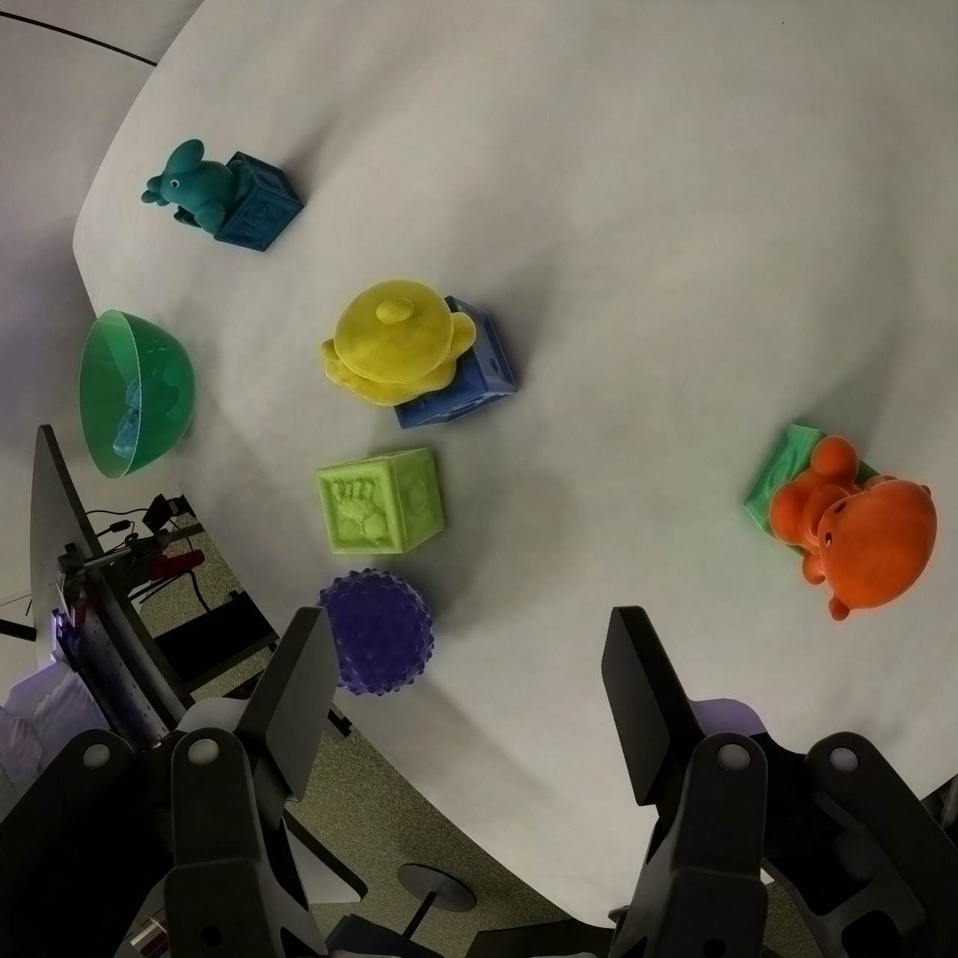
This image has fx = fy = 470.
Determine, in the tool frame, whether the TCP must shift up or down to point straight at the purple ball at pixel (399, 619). Down.
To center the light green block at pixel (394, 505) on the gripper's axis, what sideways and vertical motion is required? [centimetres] 4.5 centimetres to the left; 3.6 centimetres down.
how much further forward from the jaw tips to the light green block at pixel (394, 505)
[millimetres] 150 millimetres forward.
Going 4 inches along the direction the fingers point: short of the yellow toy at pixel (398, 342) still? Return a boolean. False
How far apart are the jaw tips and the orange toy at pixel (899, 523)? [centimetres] 13.6 centimetres.
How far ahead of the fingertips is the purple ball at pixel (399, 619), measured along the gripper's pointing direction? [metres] Roughly 0.138 metres.
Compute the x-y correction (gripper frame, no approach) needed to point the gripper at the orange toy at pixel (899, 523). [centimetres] 13.5 centimetres to the right; 1.8 centimetres up.
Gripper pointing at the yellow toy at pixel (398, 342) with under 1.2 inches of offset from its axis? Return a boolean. False
